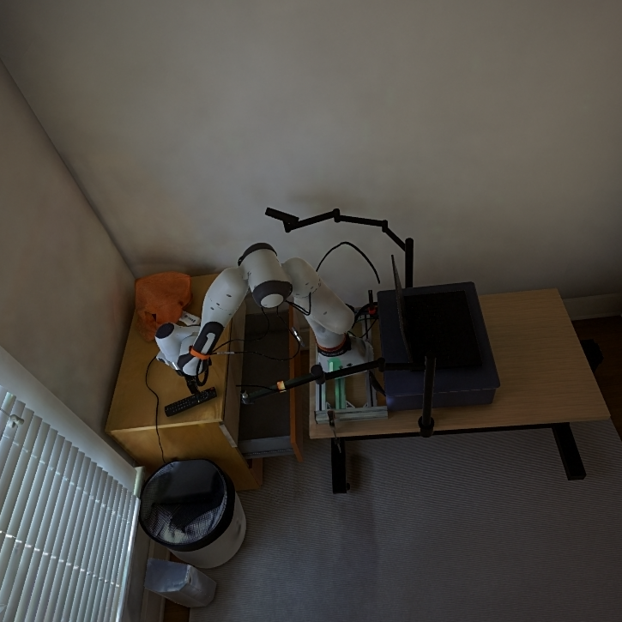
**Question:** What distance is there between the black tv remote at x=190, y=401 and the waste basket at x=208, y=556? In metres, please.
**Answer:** 0.7

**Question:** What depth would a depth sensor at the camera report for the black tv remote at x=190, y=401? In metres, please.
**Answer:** 2.0

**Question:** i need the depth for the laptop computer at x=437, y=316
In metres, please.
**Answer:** 1.9

